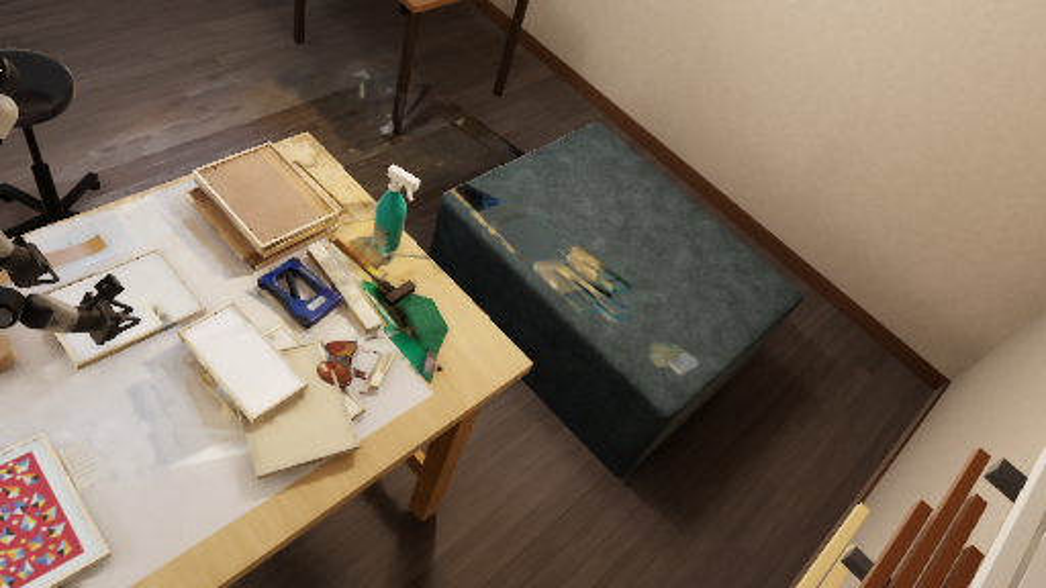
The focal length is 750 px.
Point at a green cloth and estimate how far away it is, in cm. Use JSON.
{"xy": [419, 315], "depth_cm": 192.3}
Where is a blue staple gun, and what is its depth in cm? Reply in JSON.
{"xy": [295, 309], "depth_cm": 181.3}
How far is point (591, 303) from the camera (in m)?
2.709
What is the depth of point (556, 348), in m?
2.759
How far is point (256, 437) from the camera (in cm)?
159.0
